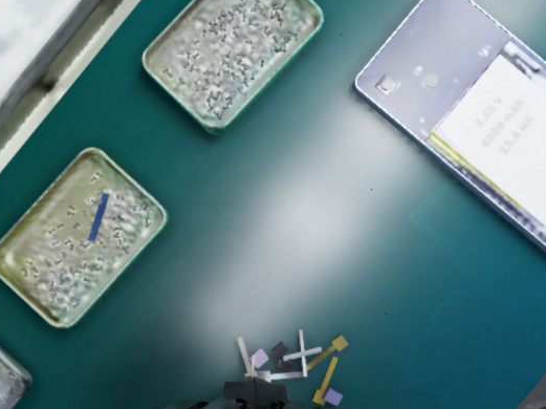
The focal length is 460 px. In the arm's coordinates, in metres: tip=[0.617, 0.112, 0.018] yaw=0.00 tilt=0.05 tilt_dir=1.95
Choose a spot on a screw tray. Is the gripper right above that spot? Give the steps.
Screw tray: pixel (240, 8)
Going straight down, the gripper lands at: (251, 367)
Offset right in the picture ≈ -0.016 m
Offset up in the picture ≈ 0.204 m
Picture right, in the arm's axes = (cos(yaw), sin(yaw)) = (cos(0.00), sin(0.00)) = (1.000, 0.000)
Picture up, in the arm's axes = (-sin(yaw), cos(yaw)) = (0.000, 1.000)
Move = offset right * picture right + offset up * picture up = -0.016 * (1.000, 0.000) + 0.204 * (0.000, 1.000) = (-0.016, 0.204) m
New position = tip + move = (0.617, 0.112) + (-0.016, 0.204) = (0.601, 0.316) m
Distance to move = sqrt((-0.016)^2 + 0.204^2) = 0.205 m
Lined up (within 0.02 m)? 0.205 >= 0.02, so no
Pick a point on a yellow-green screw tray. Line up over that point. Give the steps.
Yellow-green screw tray: pixel (41, 272)
Going straight down, the gripper lands at: (251, 367)
Offset right in the picture ≈ -0.123 m
Offset up in the picture ≈ 0.049 m
Picture right, in the arm's axes = (cos(yaw), sin(yaw)) = (cos(0.00), sin(0.00)) = (1.000, 0.000)
Picture up, in the arm's axes = (-sin(yaw), cos(yaw)) = (0.000, 1.000)
Move = offset right * picture right + offset up * picture up = -0.123 * (1.000, 0.000) + 0.049 * (0.000, 1.000) = (-0.123, 0.049) m
New position = tip + move = (0.617, 0.112) + (-0.123, 0.049) = (0.494, 0.161) m
Distance to move = sqrt((-0.123)^2 + 0.049^2) = 0.132 m
Already lined up (within 0.02 m)? 0.132 >= 0.02, so no
